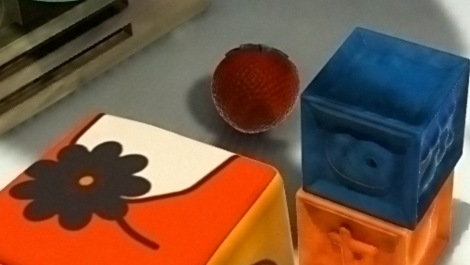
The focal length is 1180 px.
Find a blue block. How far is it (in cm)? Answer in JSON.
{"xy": [386, 114], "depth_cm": 48.0}
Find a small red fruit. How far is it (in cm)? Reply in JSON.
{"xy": [246, 91], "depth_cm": 60.5}
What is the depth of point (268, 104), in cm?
60.7
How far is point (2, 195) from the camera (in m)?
0.369
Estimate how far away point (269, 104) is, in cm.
60.7
